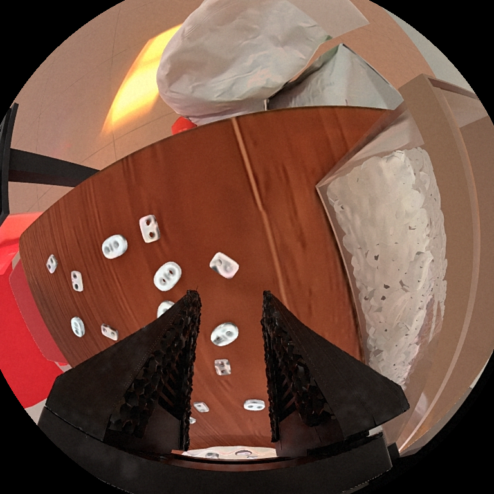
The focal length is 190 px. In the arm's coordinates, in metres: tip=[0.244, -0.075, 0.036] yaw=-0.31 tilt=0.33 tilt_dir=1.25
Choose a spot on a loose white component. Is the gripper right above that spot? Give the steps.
Loose white component: pixel (228, 268)
Spot straight below the gripper: (231, 278)
Error right in the picture ≈ -0.003 m
Error up in the picture ≈ 0.009 m
Picture right, in the arm's axes = (cos(yaw), sin(yaw)) = (cos(-0.31), sin(-0.31)) = (0.952, -0.305)
Picture up, in the arm's axes = (-sin(yaw), cos(yaw)) = (0.305, 0.952)
Move = error right × picture right + error up × picture up = -0.003 × (0.952, -0.305) + 0.009 × (0.305, 0.952) = (0.000, 0.009) m
Target = tip + move = (0.244, -0.075) + (0.000, 0.009) = (0.244, -0.066) m
Distance to move = √(0.000² + 0.009²) = 0.009 m
Lined up (within 0.02 m)? 0.009 < 0.02, so yes
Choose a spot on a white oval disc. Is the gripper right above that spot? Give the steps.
White oval disc: pixel (110, 252)
Spot straight below the gripper: (231, 278)
Error right in the picture ≈ -0.092 m
Error up in the picture ≈ 0.017 m
Picture right, in the arm's axes = (cos(yaw), sin(yaw)) = (cos(-0.31), sin(-0.31)) = (0.952, -0.305)
Picture up, in the arm's axes = (-sin(yaw), cos(yaw)) = (0.305, 0.952)
Move = error right × picture right + error up × picture up = -0.092 × (0.952, -0.305) + 0.017 × (0.305, 0.952) = (-0.082, 0.044) m
Target = tip + move = (0.244, -0.075) + (-0.082, 0.044) = (0.162, -0.031) m
Distance to move = √((-0.082)² + 0.044²) = 0.093 m
Lined up (within 0.02 m)? 0.093 ≥ 0.02, so no
